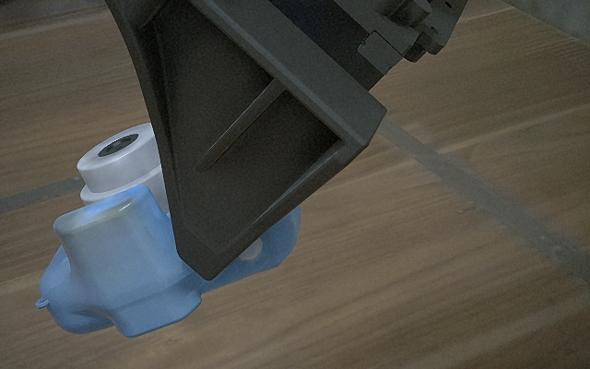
(1) How far does the spot at (57, 318) lie from the point of view of this shot? (Unit: cm)
Solution: around 32.7 centimetres
(2) quick check: the spot at (261, 174) or the spot at (424, 327) closer to cam?
Solution: the spot at (261, 174)
(3) Does the spot at (549, 306) sit beyond the 100 centimetres mark from the camera? (yes/no)
Solution: no
(4) I'm wondering how far the spot at (424, 327) is from the spot at (96, 57). (Unit: cm)
Solution: around 40.5 centimetres
